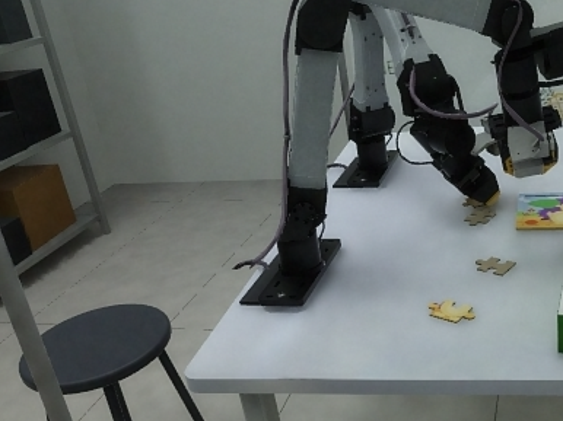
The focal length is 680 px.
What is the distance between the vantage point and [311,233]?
101.6 cm

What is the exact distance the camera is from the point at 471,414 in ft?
5.74

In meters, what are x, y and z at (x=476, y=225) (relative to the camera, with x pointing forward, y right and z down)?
(1.109, 0.328, 0.024)

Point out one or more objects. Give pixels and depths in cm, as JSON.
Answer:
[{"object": "stool", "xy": [85, 344], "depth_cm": 155.9}]

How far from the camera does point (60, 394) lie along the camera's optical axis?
0.82m

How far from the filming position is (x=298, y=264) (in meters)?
1.01

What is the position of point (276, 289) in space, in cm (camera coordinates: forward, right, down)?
(99.8, -0.5, 11.5)

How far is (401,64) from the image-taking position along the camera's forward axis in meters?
1.10

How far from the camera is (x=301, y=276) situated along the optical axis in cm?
102.2

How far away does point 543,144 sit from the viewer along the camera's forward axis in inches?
34.26

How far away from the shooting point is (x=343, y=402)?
1.91 meters
